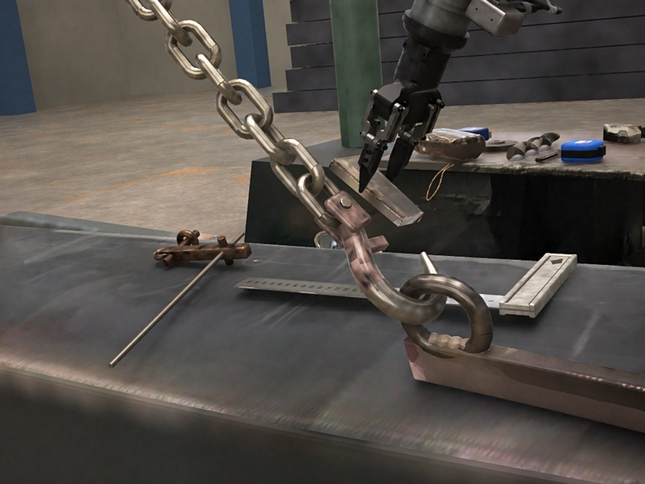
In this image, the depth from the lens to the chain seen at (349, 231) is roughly 18.8 inches.
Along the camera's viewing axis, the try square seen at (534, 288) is 21.9 inches out.
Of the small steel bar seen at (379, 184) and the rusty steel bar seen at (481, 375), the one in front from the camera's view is the rusty steel bar.
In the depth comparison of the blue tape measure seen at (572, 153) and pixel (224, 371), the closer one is pixel (224, 371).
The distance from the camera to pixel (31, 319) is 27.7 inches.
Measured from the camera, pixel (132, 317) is 26.2 inches away.
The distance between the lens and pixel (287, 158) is 19.4 inches.
